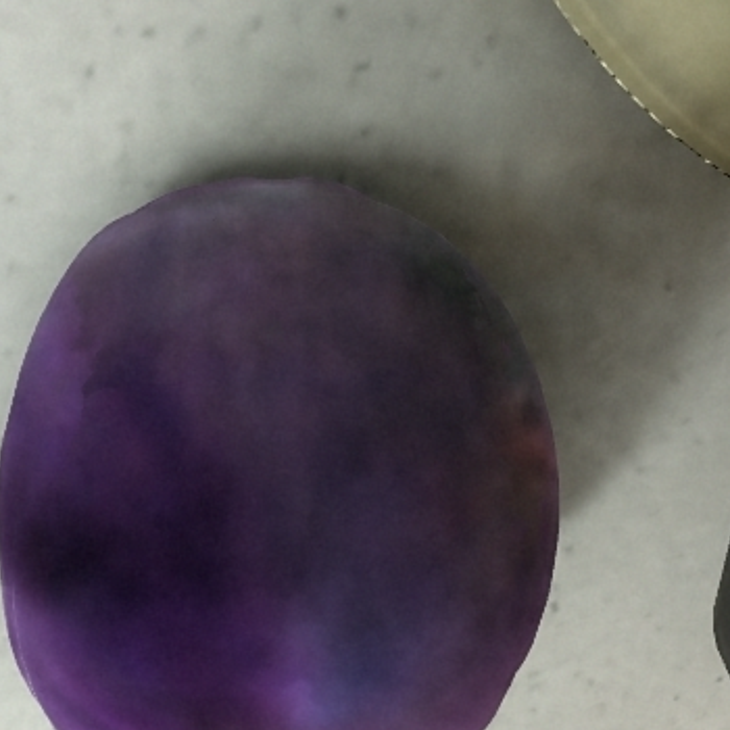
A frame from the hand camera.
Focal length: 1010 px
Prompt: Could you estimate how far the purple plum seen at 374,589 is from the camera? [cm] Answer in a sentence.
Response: The purple plum seen at 374,589 has a depth from the camera of 9.6 centimeters.

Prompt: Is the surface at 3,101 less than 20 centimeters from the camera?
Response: Yes

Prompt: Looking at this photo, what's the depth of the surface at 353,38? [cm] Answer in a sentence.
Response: Measured from the camera, the surface at 353,38 is 12.9 centimeters away.

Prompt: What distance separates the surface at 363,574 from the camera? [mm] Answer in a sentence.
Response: Seen from the camera, the surface at 363,574 lies at a depth of 95 millimeters.

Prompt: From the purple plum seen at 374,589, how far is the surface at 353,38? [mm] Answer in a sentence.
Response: A string stretched from the purple plum seen at 374,589 to the surface at 353,38 would measure 71 millimeters.

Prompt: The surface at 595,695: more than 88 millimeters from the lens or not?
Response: Yes

